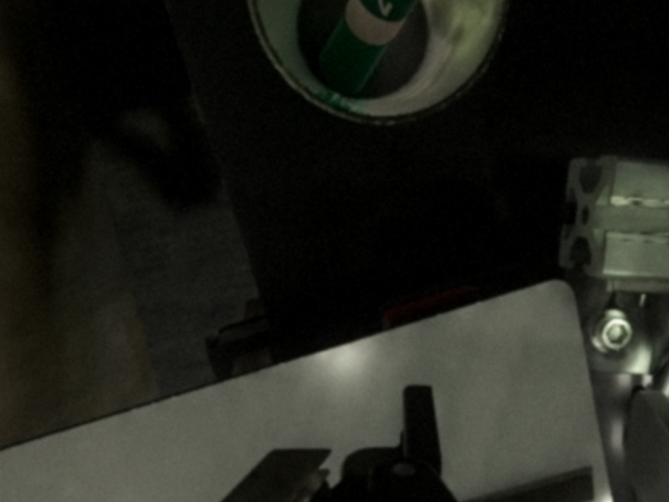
Prompt: How far into the scene is the point at x=475, y=46, counting from the camera?
Response: about 0.208 m

Prompt: Would the point at x=228, y=464 be farther from the viewpoint than the point at x=656, y=81? (Y/N)
Response: N

Prompt: Estimate depth: the point at x=486, y=432.
Response: about 0.230 m

Prompt: What's the range from the camera to the point at x=93, y=389?
Response: about 0.857 m

Prompt: What's the camera depth reading for the point at x=358, y=399?
Response: about 0.219 m

Prompt: Does the point at x=656, y=354 lie beyond 0.4 m of the camera? (Y/N)
Response: N

